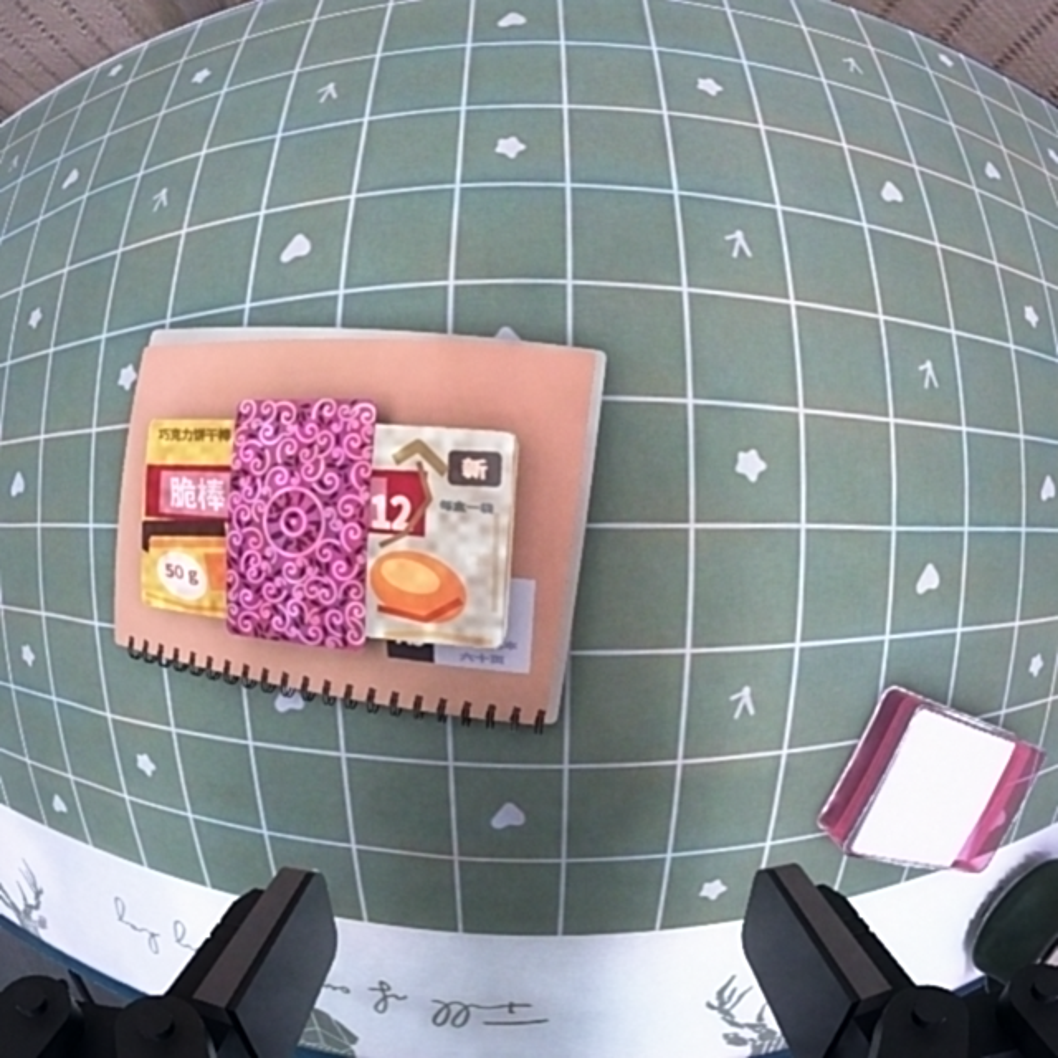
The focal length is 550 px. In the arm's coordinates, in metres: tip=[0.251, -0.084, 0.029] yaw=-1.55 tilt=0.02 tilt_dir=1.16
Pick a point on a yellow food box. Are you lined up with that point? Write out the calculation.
Yellow food box: pixel (435, 546)
Spot straight below the gripper: (540, 700)
Gap right in the picture ≈ -0.036 m
Gap up in the picture ≈ 0.061 m
Picture right, in the arm's axes = (cos(yaw), sin(yaw)) = (cos(-1.55), sin(-1.55)) = (0.021, -1.000)
Picture up, in the arm's axes = (-sin(yaw), cos(yaw)) = (1.000, 0.021)
Move = gap right · picture right + gap up · picture up = -0.036 · (0.021, -1.000) + 0.061 · (1.000, 0.021) = (0.060, 0.037) m
Goal = tip + move = (0.251, -0.084) + (0.060, 0.037) = (0.311, -0.047) m
Length of the move = √(0.060² + 0.037²) = 0.070 m
Lined up (within 0.02 m)? 0.070 ≥ 0.02, so no
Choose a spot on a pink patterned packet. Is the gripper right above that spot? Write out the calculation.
Pink patterned packet: pixel (290, 541)
Spot straight below the gripper: (540, 700)
Gap right in the picture ≈ -0.089 m
Gap up in the picture ≈ 0.063 m
Picture right, in the arm's axes = (cos(yaw), sin(yaw)) = (cos(-1.55), sin(-1.55)) = (0.021, -1.000)
Picture up, in the arm's axes = (-sin(yaw), cos(yaw)) = (1.000, 0.021)
Move = gap right · picture right + gap up · picture up = -0.089 · (0.021, -1.000) + 0.063 · (1.000, 0.021) = (0.061, 0.090) m
Goal = tip + move = (0.251, -0.084) + (0.061, 0.090) = (0.312, 0.006) m
Length of the move = √(0.061² + 0.090²) = 0.109 m
Lined up (within 0.02 m)? 0.109 ≥ 0.02, so no
